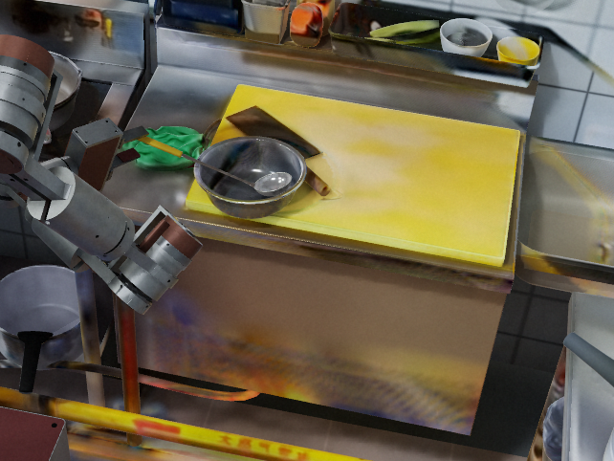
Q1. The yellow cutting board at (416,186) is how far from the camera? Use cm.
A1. About 227cm.

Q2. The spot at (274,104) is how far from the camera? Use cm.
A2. About 244cm.

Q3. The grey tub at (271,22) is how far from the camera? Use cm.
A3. About 236cm.

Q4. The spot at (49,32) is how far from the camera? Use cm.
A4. About 252cm.

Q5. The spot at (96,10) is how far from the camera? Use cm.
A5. About 247cm.

